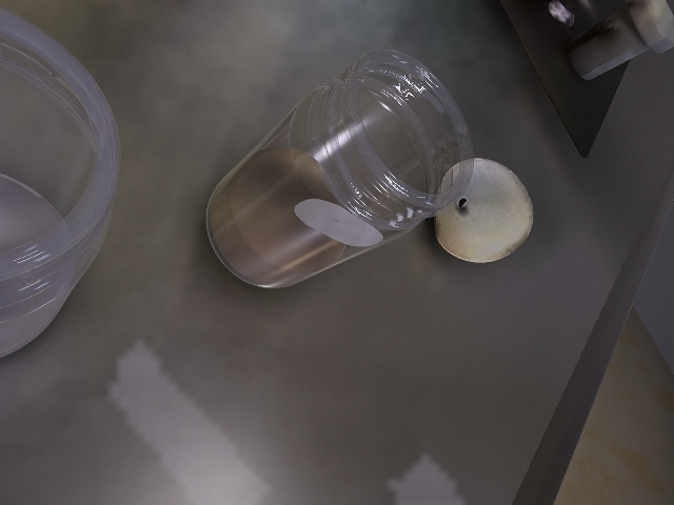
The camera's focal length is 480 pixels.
Question: Can you tell how far the whitish-grey cylinder at (602, 40) is from the camera?
Answer: Around 41.1cm.

Question: Can you tell how far the surface at (254, 402) is from the camera?
Answer: Around 17.5cm.

Question: Can you tell how far the surface at (114, 211) is from the camera?
Answer: Around 16.4cm.

Question: Can you tell how far the surface at (565, 349) is from the camera?
Answer: Around 30.3cm.

Question: Can you tell how far the surface at (350, 349) is from the camera?
Answer: Around 20.6cm.

Question: Can you tell how far the surface at (529, 152) is from the camera?
Answer: Around 34.7cm.

Question: i need the depth for the surface at (91, 473)
Answer: Around 14.0cm.

Question: Between the surface at (350, 349) and the surface at (529, 152), how far is it?
Answer: Around 22.6cm.

